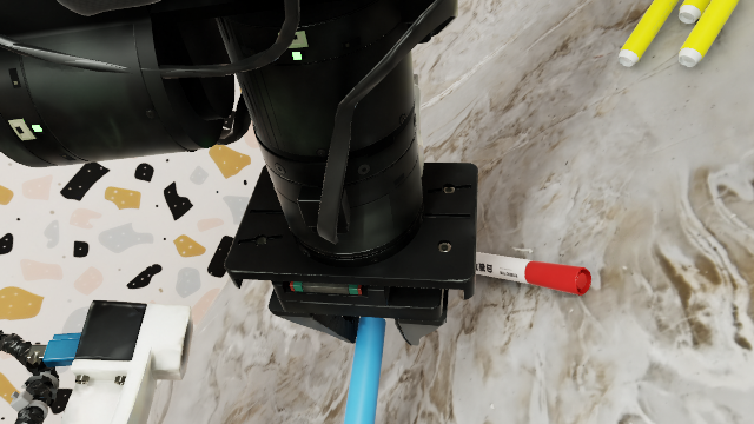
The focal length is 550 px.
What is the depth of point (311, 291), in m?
0.224
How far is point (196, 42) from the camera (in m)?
0.161
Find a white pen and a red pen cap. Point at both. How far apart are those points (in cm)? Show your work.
White pen: pixel (503, 263), depth ≈ 37.2 cm
Red pen cap: pixel (550, 278), depth ≈ 34.0 cm
Difference in the image plane ≈ 2.3 cm
Depth difference = 37.2 - 34.0 = 3.2 cm
Distance = √(difference in the image plane² + depth difference²) = √(2.3² + 3.2²) = 3.9 cm
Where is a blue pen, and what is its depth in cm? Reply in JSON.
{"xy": [366, 339], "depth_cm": 28.8}
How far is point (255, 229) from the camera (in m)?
0.236
